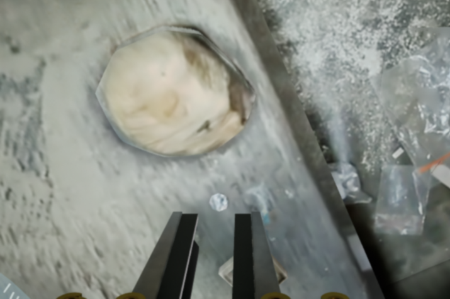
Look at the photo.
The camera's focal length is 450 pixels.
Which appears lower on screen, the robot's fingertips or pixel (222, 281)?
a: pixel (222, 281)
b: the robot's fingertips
a
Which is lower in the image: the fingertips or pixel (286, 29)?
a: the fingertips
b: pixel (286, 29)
a
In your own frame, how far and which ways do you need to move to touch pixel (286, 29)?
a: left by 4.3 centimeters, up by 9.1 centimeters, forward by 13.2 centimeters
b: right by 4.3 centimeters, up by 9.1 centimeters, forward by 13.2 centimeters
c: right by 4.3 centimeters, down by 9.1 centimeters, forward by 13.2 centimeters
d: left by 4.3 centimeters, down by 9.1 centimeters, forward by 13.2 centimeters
b
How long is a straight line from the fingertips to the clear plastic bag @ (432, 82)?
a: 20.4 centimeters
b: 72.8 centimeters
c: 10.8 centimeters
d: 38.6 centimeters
a
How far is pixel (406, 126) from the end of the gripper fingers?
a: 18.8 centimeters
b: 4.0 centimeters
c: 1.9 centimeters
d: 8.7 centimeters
a
